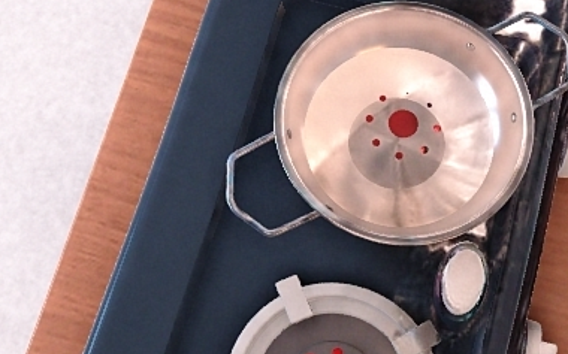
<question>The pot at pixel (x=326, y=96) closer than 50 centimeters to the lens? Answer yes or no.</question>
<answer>Yes</answer>
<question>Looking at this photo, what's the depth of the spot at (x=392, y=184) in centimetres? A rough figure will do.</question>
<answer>Approximately 36 centimeters</answer>
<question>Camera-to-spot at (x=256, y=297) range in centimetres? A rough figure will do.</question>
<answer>Approximately 36 centimeters</answer>
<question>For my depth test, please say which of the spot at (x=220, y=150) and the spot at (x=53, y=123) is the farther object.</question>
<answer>The spot at (x=53, y=123)</answer>
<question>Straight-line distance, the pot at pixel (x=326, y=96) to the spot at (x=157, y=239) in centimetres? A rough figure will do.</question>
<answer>Approximately 9 centimeters</answer>
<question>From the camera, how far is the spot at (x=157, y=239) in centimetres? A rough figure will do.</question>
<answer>Approximately 36 centimeters</answer>
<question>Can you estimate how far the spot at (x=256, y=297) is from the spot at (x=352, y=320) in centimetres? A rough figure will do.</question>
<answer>Approximately 4 centimeters</answer>
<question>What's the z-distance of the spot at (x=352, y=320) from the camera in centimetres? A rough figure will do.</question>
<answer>Approximately 35 centimeters</answer>
